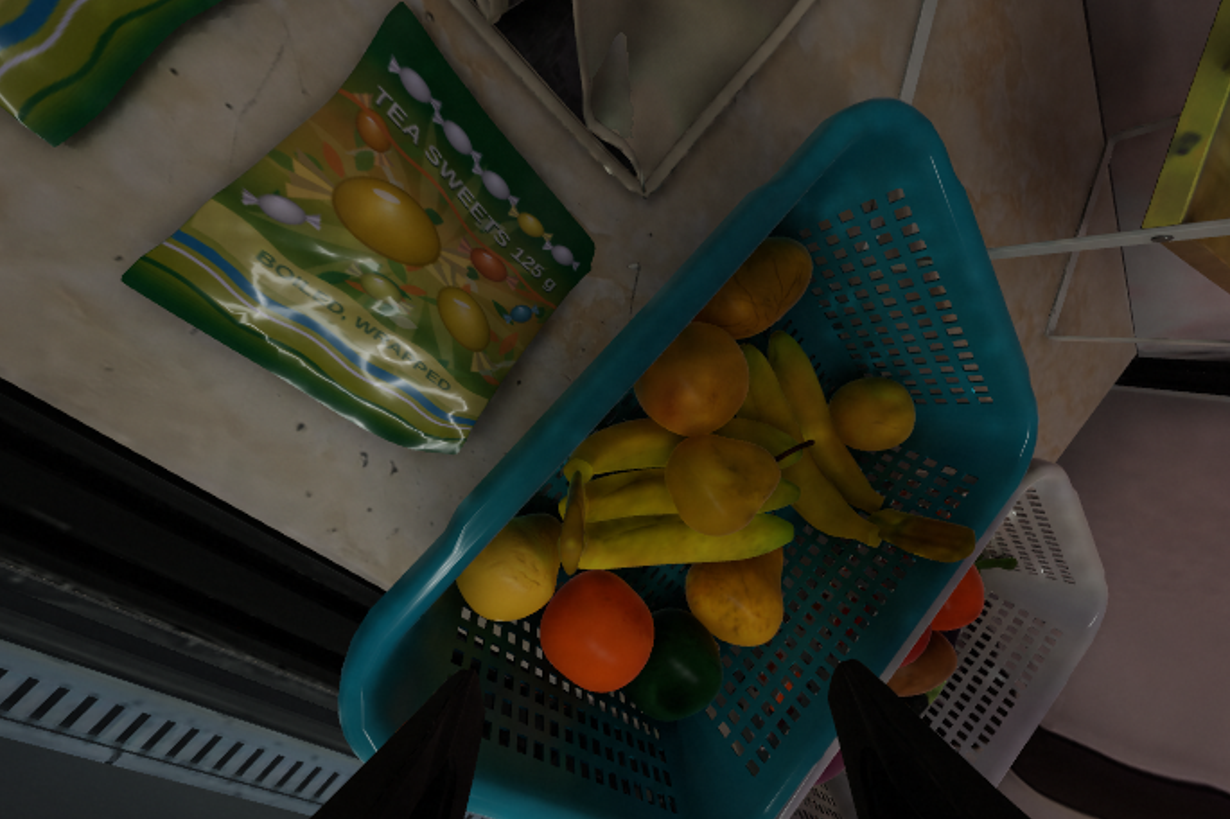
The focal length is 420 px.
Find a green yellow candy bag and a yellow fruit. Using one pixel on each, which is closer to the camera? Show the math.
Green yellow candy bag: pixel (413, 236), depth: about 19.0 cm
Yellow fruit: pixel (695, 476), depth: about 21.3 cm
Comparison: 19.0 < 21.3
Closer: green yellow candy bag
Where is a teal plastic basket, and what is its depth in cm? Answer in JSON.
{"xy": [589, 810], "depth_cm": 19.9}
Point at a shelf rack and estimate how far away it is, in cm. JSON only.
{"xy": [1218, 198], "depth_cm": 19.0}
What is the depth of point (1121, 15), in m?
0.387
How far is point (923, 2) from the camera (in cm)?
29.4
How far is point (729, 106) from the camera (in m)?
0.258
